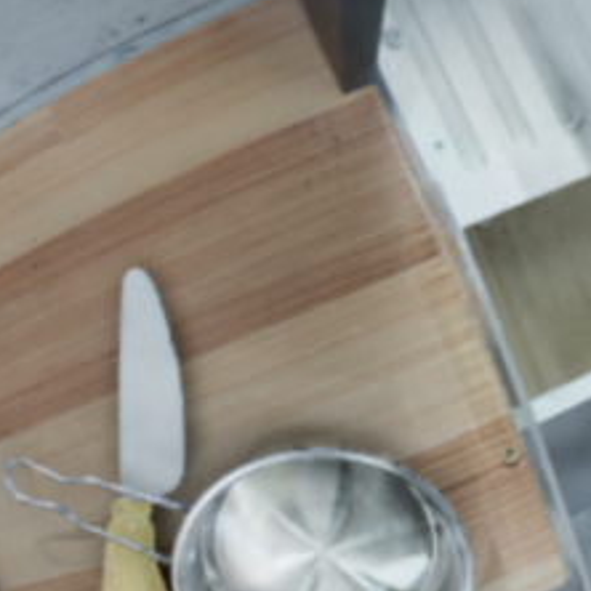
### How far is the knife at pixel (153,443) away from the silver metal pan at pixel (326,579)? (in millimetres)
Roughly 78 millimeters.

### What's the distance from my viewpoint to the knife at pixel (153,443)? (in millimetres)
Maybe 191 millimeters.

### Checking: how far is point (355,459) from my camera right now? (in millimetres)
Depth: 162 millimeters.

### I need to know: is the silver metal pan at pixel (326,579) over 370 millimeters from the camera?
no

